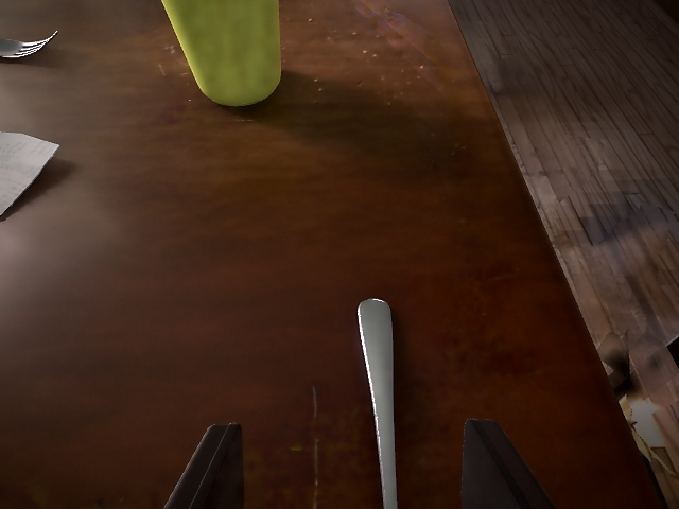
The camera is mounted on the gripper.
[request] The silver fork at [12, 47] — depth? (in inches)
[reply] Estimated at 13.5 in.
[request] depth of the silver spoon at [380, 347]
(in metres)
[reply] Close to 0.190 m.
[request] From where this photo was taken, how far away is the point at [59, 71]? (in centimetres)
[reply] That's 32.7 cm.
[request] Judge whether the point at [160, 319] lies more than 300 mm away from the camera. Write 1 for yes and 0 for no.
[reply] 0
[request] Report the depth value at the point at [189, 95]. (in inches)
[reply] Close to 12.2 in.
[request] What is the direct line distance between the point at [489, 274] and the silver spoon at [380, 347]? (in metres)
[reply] roughly 0.074 m
